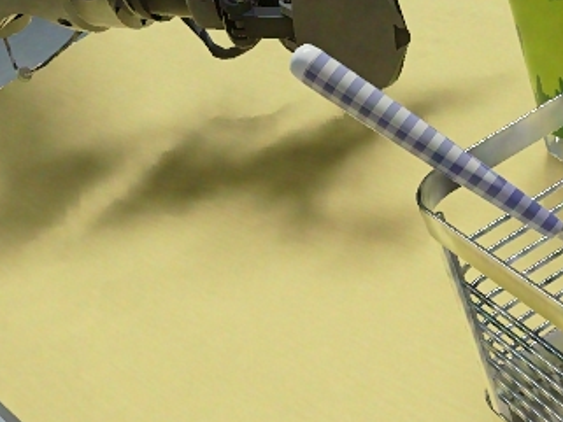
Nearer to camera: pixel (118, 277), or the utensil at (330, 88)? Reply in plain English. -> Out of pixel (118, 277) and the utensil at (330, 88), closest to the camera is the utensil at (330, 88).
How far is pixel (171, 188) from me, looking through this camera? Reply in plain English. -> Seen from the camera, pixel (171, 188) lies at a depth of 62.1 cm.
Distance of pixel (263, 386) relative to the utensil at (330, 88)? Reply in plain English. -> The vector from the utensil at (330, 88) to pixel (263, 386) has a length of 16.4 cm.
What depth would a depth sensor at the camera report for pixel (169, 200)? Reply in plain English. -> Pixel (169, 200) lies at roughly 61.1 cm from the camera.
